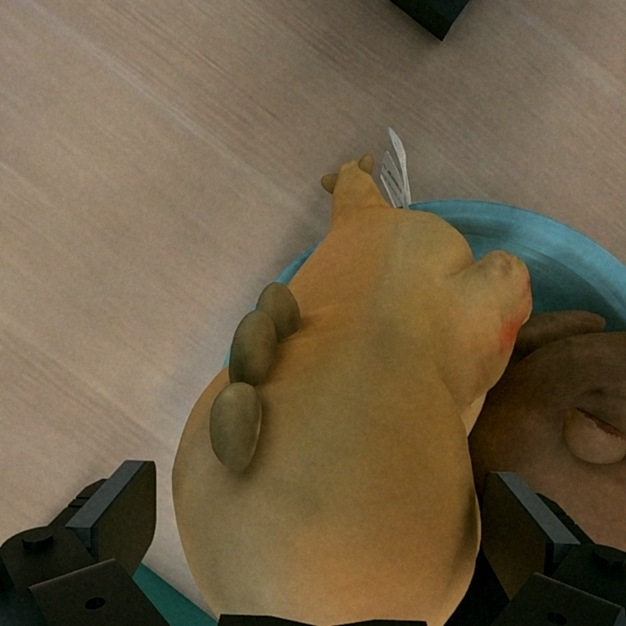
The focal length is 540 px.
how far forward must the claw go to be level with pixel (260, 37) ~8.3 in
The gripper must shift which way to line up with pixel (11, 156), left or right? Left
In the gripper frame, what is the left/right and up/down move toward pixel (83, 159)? Left: 5.9 in, up: 4.9 in
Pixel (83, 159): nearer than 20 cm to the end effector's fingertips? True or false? False
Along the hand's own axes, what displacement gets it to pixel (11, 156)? Left: 7.7 in, up: 4.9 in, forward: 8.3 in
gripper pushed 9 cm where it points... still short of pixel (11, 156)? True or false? True
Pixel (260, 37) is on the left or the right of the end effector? Left
